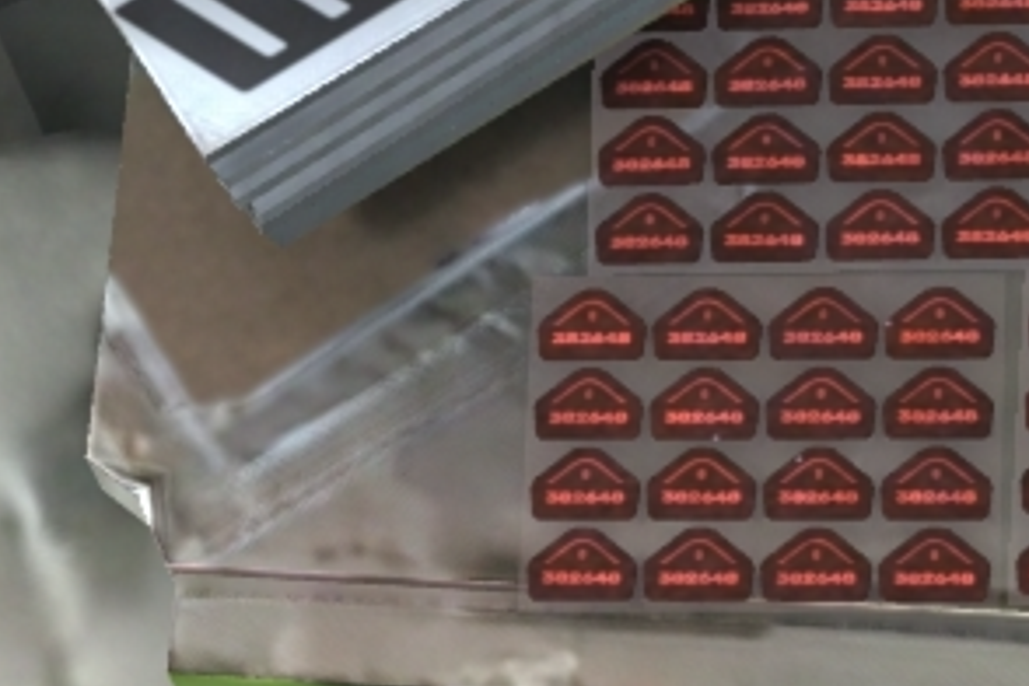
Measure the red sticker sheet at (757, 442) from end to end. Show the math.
Actual size ≈ 16.2 cm
Endpoints: (525, 442), (1001, 442)
Apparent size = 1001 - 525 = 476 px
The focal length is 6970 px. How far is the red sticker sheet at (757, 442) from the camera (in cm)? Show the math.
Distance from the camera = focal length × actual size / apparent size = 6970 × 16.2 / 476 = 237.2 cm
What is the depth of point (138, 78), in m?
2.478
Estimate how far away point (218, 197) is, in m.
2.455
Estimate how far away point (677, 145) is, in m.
2.428
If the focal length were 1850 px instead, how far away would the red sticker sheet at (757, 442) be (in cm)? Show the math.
Distance from the camera = focal length × actual size / apparent size = 1850 × 16.2 / 476 = 63.0 cm
